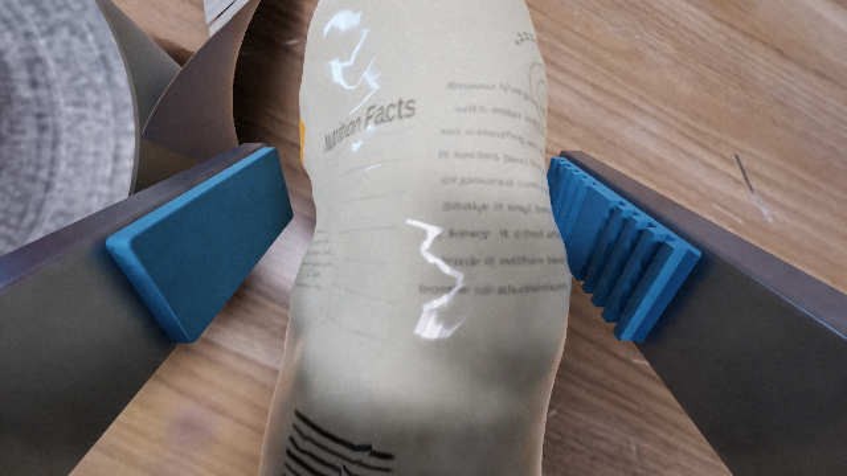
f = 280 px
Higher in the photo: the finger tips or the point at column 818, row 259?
In the photo, the finger tips appear higher than the point at column 818, row 259.
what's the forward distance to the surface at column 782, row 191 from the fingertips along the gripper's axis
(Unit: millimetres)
Roughly 53mm ahead of the tips.
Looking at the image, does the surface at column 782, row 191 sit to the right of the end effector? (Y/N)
Y
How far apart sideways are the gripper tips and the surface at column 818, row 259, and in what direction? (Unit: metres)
About 0.203m to the right, I think.
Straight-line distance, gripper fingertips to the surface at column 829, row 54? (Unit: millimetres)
252mm.
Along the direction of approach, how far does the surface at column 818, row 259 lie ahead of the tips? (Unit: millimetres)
Estimated 34mm.
